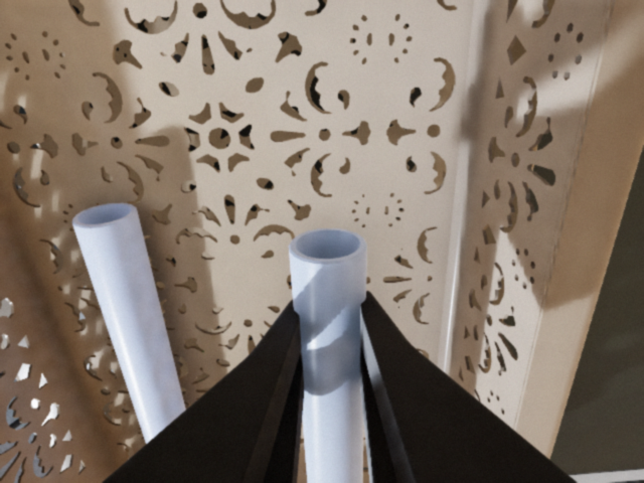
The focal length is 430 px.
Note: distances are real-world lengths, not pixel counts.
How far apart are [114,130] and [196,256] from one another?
0.048m

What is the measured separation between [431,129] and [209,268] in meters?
0.101

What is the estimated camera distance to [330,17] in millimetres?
117

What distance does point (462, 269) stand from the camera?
5.83 inches

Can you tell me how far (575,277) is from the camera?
100 millimetres

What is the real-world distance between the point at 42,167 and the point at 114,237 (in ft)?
0.116

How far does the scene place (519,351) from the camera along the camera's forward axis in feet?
0.381

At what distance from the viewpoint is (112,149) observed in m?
0.135

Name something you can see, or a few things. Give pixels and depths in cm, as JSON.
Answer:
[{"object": "stacked beige baskets", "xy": [560, 285], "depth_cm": 10.1}, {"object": "white pole", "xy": [103, 250], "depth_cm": 13.1}]

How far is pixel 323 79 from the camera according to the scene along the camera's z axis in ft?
0.407

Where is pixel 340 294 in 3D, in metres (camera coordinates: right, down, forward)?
(0.004, 0.012, 0.099)

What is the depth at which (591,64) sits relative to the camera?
0.265ft

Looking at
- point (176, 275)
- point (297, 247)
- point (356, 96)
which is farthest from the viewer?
point (176, 275)

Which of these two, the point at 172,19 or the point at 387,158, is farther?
the point at 172,19

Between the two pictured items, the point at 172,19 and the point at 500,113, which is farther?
the point at 172,19

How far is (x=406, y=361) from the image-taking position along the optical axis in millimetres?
76

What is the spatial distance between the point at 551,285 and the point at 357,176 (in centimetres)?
6.4

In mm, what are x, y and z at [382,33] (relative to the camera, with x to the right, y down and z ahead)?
(17, -57, 118)
